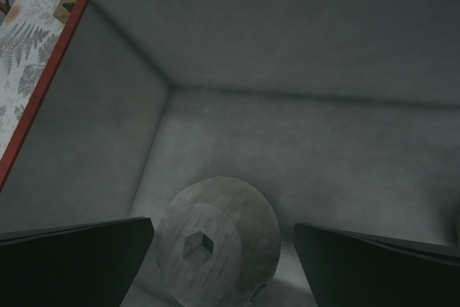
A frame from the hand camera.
**Question:** Homework: given the wrist camera view, must the robot's hand move up or down to point directly at the point at (191, 94)?
**Answer:** Up

**Question:** Homework: given the wrist camera view, must the robot's hand move up or down to point directly at the point at (413, 66)?
**Answer:** Up

**Question:** Homework: given the wrist camera view, must the robot's hand move up or down to point directly at the point at (52, 24)?
**Answer:** Up

**Question:** Robot self-check: advance 5 centimetres in gripper direction; still short of the point at (191, 94)? Answer yes or no.
**Answer:** Yes

**Question:** Does the point at (52, 24) sit on the left-hand side of the gripper in this picture? Answer yes or no.
**Answer:** Yes

**Question:** Could you work out how far sideways the hand must move to line up with the point at (191, 94)?
**Answer:** Left 2.9 centimetres

**Question:** Measured only along the gripper's pointing direction, how far away from the fingertips is the point at (413, 66)?
**Answer:** Roughly 2.6 centimetres

